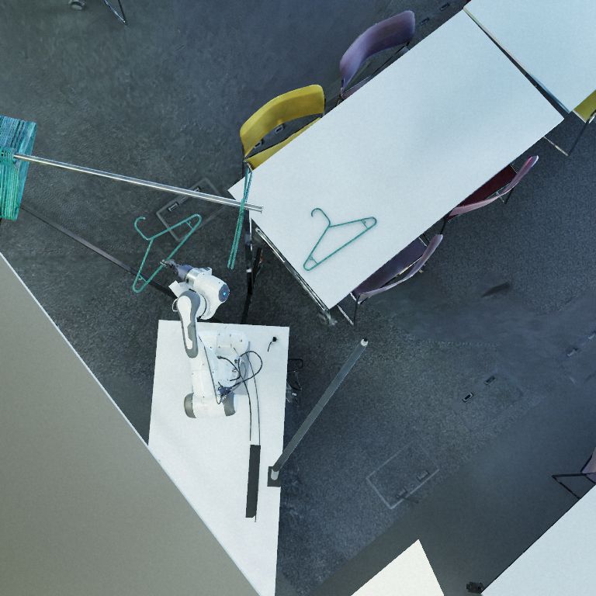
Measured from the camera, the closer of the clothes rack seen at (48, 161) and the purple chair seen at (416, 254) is the clothes rack.
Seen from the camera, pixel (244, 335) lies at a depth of 4.44 m.
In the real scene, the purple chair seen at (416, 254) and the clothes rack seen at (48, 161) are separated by 2.00 m, point to point.
